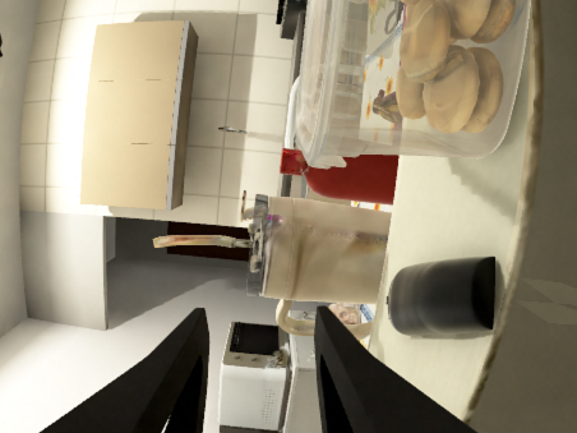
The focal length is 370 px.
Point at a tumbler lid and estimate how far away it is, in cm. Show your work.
Location: (259, 242)
Edges: (247, 296), (255, 194)
Apparent size = √((255 - 247)² + (296 - 194)²) = 102 px
Real size ≈ 9.9 cm
Depth = focal length · real size / apparent size = 370 · 9.9 / 102 = 35.9 cm
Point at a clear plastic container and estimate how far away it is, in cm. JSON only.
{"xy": [340, 17], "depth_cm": 9.9}
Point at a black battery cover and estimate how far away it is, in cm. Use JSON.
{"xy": [435, 288], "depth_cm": 16.0}
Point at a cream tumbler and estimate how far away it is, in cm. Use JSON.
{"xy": [305, 234], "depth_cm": 33.1}
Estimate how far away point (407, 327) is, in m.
0.203
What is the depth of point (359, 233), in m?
0.335
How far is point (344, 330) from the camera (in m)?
0.091
